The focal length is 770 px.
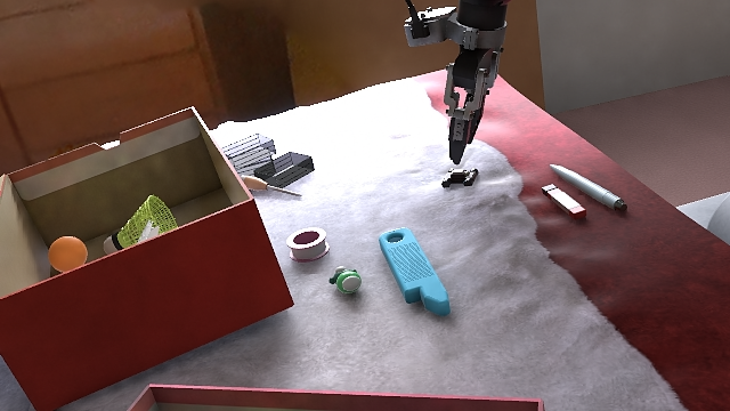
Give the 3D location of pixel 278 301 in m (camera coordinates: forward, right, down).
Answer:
(0.684, -0.077, 0.086)

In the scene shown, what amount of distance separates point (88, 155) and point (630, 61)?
1.872 meters

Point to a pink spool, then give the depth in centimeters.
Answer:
[310, 239], 81.5 centimeters

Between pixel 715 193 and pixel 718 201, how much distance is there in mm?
595

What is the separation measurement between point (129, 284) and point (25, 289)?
7.7 cm

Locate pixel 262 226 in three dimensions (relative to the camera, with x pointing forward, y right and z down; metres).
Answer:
(0.651, -0.086, 0.018)

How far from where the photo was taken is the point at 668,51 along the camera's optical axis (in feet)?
7.658

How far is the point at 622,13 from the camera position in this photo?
226.5cm

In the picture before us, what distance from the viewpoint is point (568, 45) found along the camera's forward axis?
7.504 ft

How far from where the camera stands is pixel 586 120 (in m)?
2.286

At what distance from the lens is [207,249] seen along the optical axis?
0.640 meters

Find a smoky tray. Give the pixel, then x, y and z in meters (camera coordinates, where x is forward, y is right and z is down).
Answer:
(289,171), at (0.967, -0.095, -0.042)

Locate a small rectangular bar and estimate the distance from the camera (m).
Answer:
(560, 195), 0.794 m

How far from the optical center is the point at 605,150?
2085 mm

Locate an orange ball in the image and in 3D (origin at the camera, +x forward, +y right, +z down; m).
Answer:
[67, 256], at (0.824, -0.318, 0.054)

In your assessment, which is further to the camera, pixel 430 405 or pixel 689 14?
pixel 689 14

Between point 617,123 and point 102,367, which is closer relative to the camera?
point 102,367

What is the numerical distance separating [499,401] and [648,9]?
82.67 inches

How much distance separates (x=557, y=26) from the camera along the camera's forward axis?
225.9cm

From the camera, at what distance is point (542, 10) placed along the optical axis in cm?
223.4

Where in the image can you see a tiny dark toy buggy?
(449,177)

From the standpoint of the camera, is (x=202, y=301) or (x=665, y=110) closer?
(x=202, y=301)
